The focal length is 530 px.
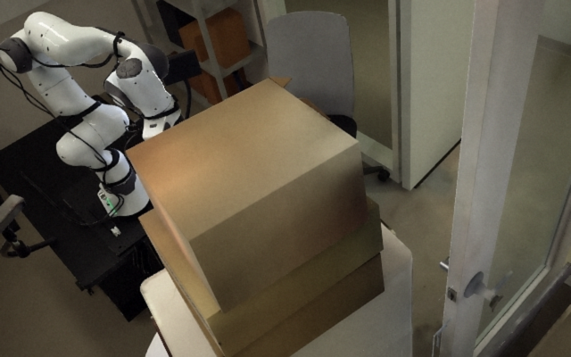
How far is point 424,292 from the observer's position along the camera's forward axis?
2656 millimetres

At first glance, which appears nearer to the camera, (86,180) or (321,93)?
(86,180)

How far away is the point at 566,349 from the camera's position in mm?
2348

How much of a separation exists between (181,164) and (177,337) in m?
0.393

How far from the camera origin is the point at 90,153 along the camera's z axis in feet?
5.533

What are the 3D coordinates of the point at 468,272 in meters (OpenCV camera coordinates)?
(0.514, 0.264, 1.474)

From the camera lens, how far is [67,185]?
2.162 m

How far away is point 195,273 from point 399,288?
45.0cm

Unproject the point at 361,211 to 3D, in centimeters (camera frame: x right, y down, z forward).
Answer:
(11.2, 4.9, 77.2)

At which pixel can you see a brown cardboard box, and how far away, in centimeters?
(293, 190), 67.0 centimeters

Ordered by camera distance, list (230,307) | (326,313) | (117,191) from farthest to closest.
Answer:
(117,191), (326,313), (230,307)

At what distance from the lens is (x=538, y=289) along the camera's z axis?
233.5 cm

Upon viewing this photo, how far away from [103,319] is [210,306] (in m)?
2.376

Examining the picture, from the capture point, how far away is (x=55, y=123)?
2.478 m

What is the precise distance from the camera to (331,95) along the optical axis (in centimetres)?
288.3

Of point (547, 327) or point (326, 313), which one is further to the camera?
point (547, 327)

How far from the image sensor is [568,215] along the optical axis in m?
2.045

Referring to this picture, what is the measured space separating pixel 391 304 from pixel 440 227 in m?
1.954
